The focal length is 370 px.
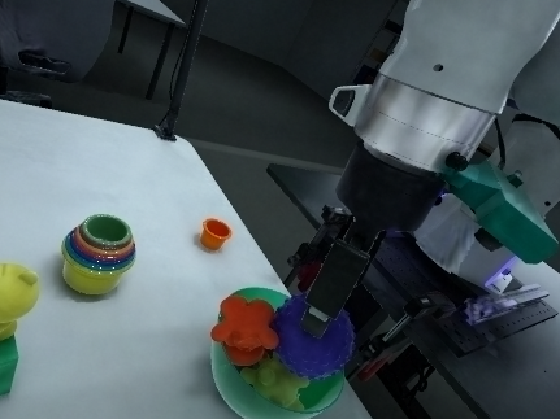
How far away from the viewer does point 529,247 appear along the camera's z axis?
9.21 inches

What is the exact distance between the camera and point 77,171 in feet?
1.931

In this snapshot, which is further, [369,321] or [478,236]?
[369,321]

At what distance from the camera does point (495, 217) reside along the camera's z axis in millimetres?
235

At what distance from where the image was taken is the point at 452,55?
0.759 ft

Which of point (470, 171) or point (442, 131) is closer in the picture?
point (442, 131)

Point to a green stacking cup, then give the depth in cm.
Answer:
(101, 230), 43.2 cm

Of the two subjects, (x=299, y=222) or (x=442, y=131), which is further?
(x=299, y=222)

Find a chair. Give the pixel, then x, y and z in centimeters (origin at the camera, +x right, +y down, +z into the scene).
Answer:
(42, 35), at (-93.3, -68.0, 132.1)

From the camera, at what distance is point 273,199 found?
2.326m

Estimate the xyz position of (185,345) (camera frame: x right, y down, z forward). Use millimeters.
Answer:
(-116, 163, 433)

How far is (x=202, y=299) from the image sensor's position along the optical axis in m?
0.505

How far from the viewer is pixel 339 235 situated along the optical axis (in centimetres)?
31.8

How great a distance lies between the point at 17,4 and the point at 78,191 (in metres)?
1.171

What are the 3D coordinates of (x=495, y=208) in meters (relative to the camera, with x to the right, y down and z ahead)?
(0.128, -0.001, 0.234)

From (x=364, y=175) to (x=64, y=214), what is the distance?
433mm

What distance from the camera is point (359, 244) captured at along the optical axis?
284 mm

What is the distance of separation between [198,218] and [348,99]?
41.4 cm

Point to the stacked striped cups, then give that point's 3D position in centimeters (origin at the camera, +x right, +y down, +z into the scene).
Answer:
(74, 273), at (-23.7, 7.3, 39.9)

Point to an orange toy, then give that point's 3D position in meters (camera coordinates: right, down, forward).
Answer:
(254, 319), at (-0.029, 0.110, 0.366)

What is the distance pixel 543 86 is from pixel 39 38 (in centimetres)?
164.8
